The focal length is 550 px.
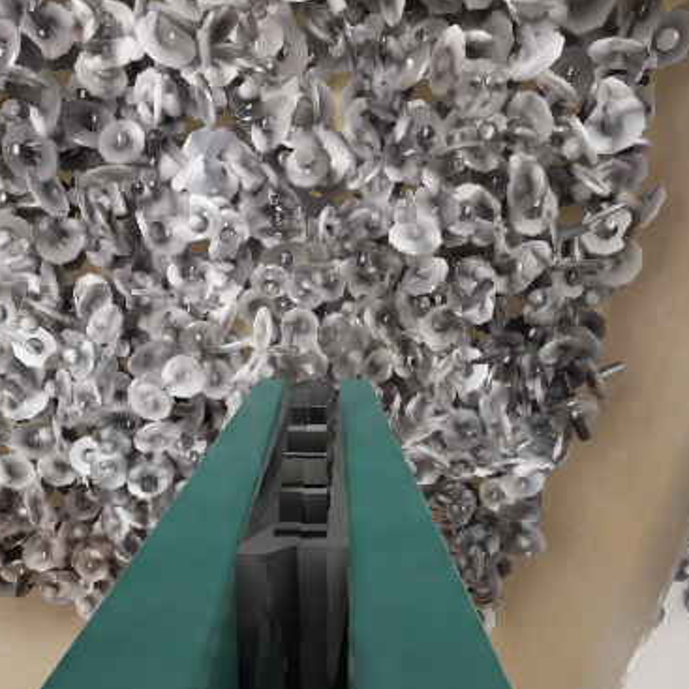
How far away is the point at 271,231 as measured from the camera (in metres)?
0.106

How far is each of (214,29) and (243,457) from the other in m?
0.083

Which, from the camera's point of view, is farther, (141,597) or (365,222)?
(365,222)

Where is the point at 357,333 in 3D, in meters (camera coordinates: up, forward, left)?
(0.001, 0.113, -0.003)

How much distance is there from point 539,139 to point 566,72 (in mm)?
13

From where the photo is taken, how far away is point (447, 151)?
0.105 metres

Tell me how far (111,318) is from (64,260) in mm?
15

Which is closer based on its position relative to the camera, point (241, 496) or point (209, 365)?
point (241, 496)

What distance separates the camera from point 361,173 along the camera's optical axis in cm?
10.6

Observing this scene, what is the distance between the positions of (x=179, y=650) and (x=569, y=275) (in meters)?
0.107

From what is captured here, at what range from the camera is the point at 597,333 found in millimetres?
120

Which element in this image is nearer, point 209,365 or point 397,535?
point 397,535

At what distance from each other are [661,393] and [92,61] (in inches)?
4.51

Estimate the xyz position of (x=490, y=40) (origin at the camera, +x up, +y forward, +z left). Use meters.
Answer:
(0.050, 0.106, -0.025)

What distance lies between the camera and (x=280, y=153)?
0.111 m

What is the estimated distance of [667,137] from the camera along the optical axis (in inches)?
4.52

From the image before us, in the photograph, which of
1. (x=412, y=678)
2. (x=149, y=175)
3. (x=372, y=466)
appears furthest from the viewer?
(x=149, y=175)

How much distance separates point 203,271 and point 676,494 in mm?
95

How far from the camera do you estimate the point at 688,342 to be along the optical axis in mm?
99

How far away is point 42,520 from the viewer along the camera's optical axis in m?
0.112

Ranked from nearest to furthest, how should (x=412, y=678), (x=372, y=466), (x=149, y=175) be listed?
(x=412, y=678)
(x=372, y=466)
(x=149, y=175)

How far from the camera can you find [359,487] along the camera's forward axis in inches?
1.72

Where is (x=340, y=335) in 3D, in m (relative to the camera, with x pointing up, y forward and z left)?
(0.001, 0.105, 0.001)
